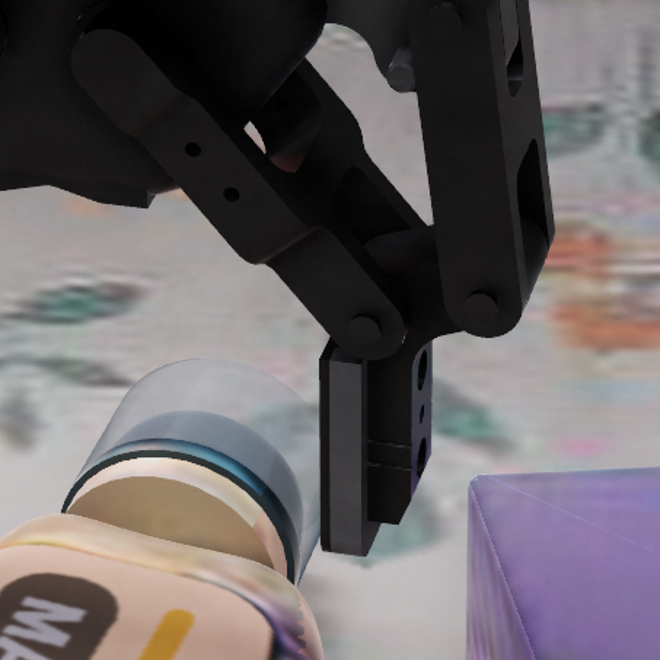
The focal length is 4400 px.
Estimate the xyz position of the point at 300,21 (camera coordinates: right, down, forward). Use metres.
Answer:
(-0.004, -0.045, 0.645)

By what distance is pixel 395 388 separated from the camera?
0.68m

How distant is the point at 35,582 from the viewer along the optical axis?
0.72 m

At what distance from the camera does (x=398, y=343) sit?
2.187 feet

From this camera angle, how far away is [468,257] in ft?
2.15

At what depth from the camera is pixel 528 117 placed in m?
0.66

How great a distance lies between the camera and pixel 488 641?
742 millimetres

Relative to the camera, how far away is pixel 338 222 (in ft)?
2.17

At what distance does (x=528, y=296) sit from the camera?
2.172 feet

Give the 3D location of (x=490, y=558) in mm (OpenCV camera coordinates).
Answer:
(27, 38, 733)

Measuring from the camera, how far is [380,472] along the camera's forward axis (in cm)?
68.6
